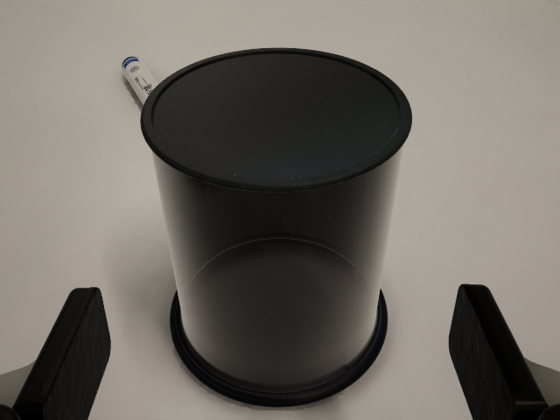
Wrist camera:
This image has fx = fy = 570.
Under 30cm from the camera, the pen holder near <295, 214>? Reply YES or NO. YES
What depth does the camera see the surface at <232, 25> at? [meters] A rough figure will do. 0.48m
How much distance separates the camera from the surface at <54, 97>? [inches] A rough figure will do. 15in
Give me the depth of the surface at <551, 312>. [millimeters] 242mm
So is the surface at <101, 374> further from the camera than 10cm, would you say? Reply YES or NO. YES
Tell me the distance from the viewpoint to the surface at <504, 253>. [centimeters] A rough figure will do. 27cm
